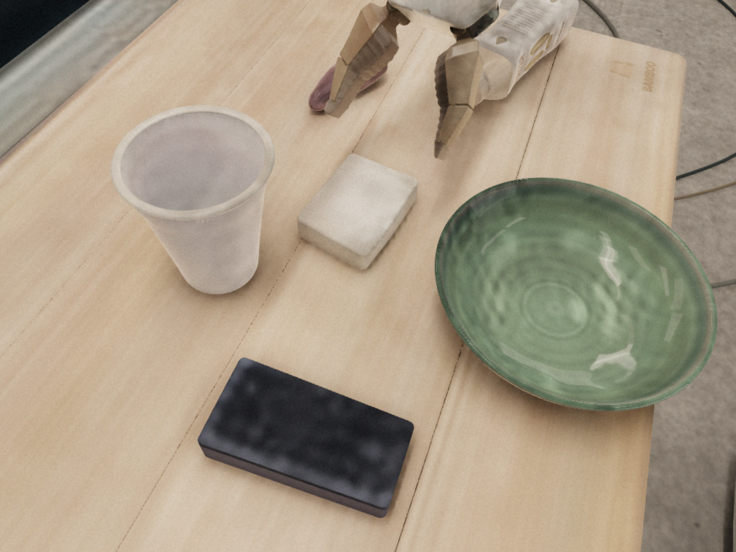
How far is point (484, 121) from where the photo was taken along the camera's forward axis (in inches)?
24.19

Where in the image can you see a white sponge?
(346, 216)

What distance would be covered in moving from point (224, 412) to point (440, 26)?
0.332m

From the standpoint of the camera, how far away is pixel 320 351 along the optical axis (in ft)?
1.493

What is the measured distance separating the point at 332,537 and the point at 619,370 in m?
0.233

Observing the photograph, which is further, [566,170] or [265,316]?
[566,170]

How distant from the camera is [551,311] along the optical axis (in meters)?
0.475

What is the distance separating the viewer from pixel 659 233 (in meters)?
0.476

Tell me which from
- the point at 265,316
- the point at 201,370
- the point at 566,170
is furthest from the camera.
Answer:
the point at 566,170

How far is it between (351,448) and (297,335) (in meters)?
0.108

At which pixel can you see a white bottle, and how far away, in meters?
(541, 30), 0.625 meters

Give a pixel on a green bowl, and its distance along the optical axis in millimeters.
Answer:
(610, 319), 472 millimeters

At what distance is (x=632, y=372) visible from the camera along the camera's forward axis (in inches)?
17.06

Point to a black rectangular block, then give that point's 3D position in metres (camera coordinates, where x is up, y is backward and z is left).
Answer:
[273, 421], at (-0.095, -0.394, 0.062)

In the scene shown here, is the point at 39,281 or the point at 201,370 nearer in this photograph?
the point at 201,370

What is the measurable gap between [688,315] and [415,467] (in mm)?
231

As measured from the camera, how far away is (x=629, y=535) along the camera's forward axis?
0.391m

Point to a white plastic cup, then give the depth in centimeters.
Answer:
[183, 173], 45.4 centimeters

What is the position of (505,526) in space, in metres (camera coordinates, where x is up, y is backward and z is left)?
(-0.160, -0.391, -0.088)

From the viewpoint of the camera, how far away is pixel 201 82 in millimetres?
628

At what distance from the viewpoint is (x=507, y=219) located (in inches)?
19.72

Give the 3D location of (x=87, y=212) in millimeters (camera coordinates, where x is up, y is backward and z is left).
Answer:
(56, -520, 246)
